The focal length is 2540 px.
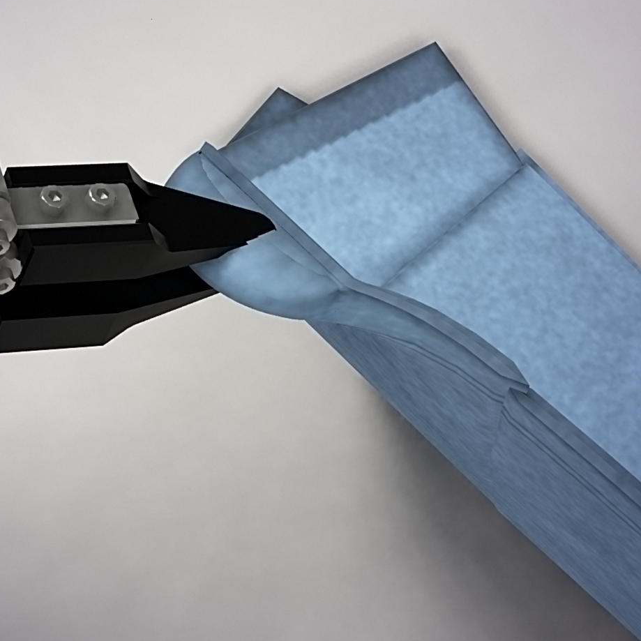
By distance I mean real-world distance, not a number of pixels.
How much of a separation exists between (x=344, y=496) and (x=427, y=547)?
0.096 feet

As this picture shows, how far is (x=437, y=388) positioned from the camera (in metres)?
0.57

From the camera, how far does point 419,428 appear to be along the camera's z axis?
66.7 centimetres

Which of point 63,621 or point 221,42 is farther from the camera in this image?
point 221,42

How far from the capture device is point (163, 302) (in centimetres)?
52.1

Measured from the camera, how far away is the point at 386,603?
2.505 feet

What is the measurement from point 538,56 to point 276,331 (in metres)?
0.12

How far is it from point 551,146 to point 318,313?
0.29 meters

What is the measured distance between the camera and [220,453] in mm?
776

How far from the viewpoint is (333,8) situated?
0.82m

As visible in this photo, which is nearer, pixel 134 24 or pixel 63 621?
pixel 63 621

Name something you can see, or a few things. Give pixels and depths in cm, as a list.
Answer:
- shirt (531,355): 76.7 cm

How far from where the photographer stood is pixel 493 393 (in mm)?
540

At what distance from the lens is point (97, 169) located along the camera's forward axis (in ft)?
1.65

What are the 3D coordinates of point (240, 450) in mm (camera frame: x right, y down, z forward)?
(-25, 40, 776)

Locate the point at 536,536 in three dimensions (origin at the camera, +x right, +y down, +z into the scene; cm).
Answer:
(5.5, 5.5, 64.9)

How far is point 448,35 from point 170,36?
8.9 centimetres

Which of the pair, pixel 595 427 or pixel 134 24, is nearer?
pixel 595 427
